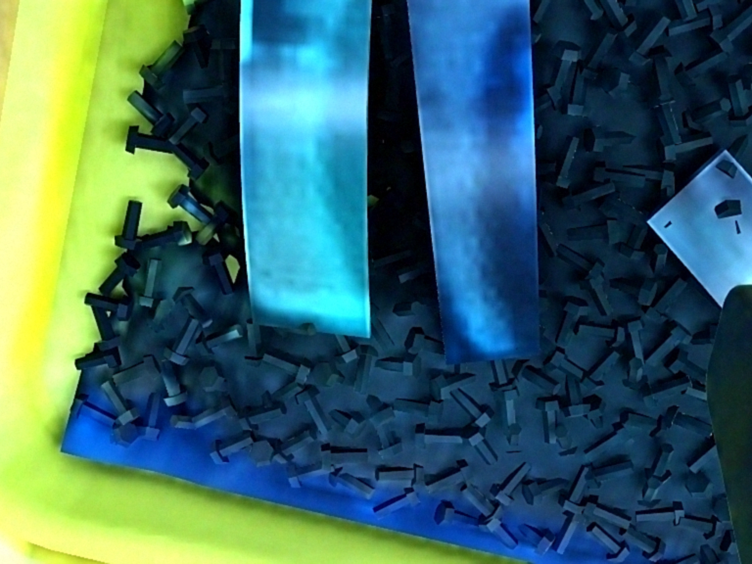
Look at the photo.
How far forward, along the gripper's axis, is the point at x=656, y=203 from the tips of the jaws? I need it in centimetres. 6.8
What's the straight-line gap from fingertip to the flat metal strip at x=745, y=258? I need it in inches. 3.7
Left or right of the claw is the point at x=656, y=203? right
